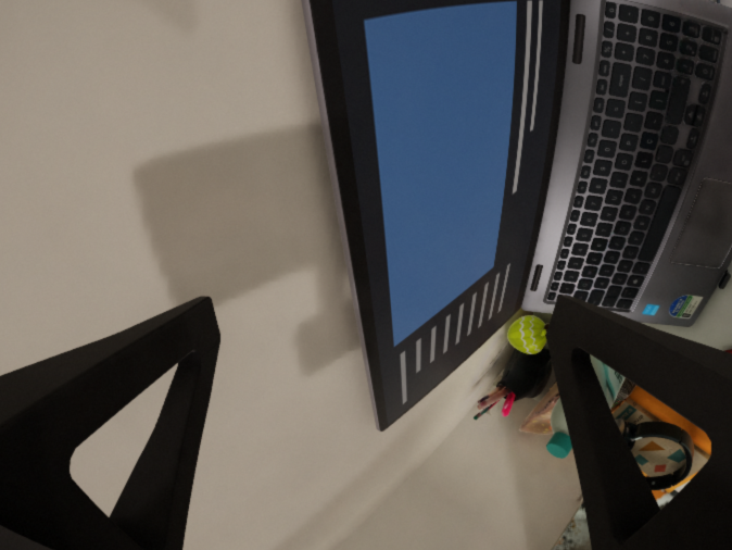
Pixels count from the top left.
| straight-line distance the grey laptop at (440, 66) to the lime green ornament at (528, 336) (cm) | 49.3 |
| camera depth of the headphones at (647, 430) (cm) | 48.0 |
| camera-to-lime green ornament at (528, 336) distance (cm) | 57.8 |
